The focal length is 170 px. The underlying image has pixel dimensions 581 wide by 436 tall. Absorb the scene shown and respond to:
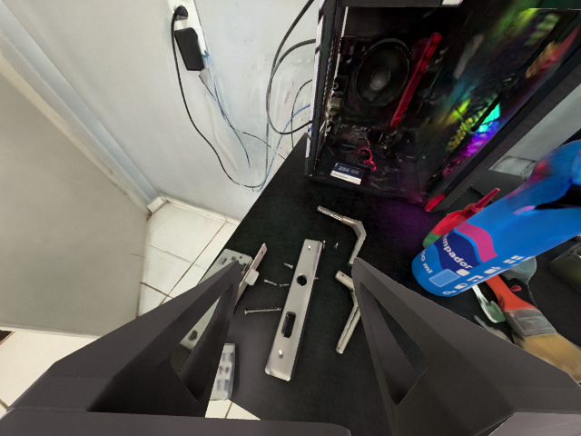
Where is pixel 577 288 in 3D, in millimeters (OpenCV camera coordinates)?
(429, 105, 257)

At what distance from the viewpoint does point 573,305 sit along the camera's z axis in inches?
9.68

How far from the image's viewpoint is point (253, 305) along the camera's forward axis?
9.55 inches

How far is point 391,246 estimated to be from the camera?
0.304 meters

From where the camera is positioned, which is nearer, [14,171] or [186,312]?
[186,312]

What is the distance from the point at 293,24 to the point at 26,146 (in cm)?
100.3

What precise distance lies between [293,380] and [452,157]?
16.16 inches

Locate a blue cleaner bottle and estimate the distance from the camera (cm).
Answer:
[497,226], 16.5 cm

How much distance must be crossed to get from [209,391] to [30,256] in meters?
0.902

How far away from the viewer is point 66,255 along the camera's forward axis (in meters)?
0.639

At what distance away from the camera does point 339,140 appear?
46.2 cm

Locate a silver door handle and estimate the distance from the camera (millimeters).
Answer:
(360, 234), 297 millimeters

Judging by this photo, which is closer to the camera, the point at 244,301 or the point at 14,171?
the point at 244,301

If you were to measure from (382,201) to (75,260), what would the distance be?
109.1 cm

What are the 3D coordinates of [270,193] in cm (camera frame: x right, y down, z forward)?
(-4.4, -5.6, 38.7)

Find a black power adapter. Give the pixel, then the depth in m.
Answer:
(187,49), 0.470 m

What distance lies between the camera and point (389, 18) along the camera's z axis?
287 mm

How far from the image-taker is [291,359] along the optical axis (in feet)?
0.658

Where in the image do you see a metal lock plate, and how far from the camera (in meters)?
(282, 369), 0.195 meters

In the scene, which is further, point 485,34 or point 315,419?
point 485,34

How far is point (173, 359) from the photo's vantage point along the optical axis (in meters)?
0.193
